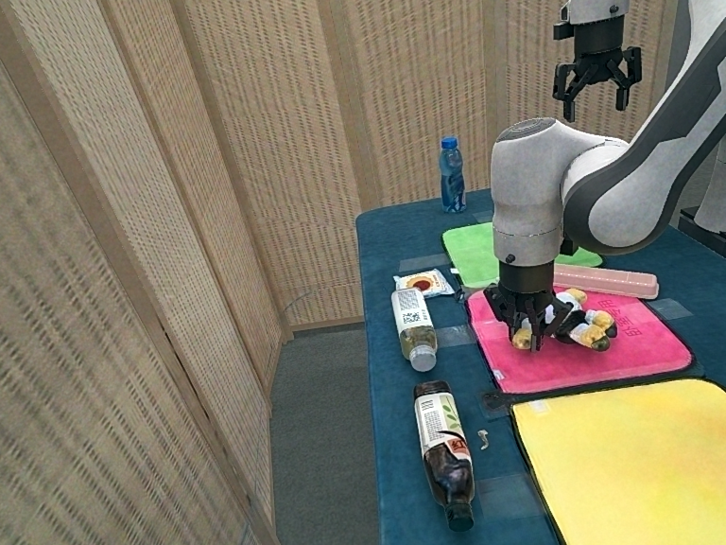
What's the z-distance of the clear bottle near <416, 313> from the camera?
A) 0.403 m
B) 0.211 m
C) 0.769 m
C
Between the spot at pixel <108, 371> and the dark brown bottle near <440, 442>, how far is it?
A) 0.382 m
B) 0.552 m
B
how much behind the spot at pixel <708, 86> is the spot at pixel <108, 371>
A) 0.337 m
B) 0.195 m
A
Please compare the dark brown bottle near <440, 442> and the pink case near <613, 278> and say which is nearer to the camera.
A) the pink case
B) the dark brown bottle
B
